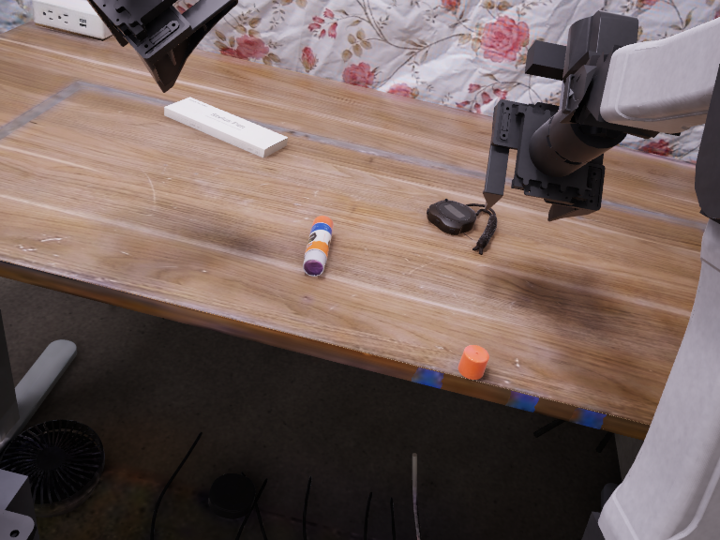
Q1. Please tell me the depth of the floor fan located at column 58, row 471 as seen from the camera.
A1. Approx. 1411 mm

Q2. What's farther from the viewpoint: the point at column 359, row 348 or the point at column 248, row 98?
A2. The point at column 248, row 98

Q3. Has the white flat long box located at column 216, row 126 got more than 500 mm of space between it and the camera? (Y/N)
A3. Y

